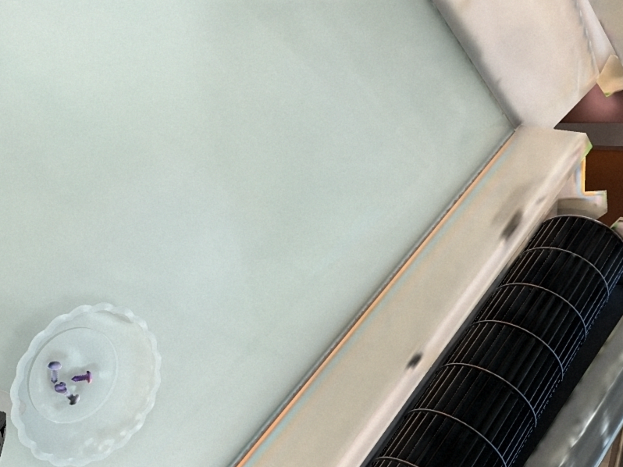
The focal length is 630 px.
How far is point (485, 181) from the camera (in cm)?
56.7
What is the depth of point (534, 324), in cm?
51.7
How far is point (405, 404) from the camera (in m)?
0.511
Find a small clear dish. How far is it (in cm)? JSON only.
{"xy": [101, 408], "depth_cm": 34.8}
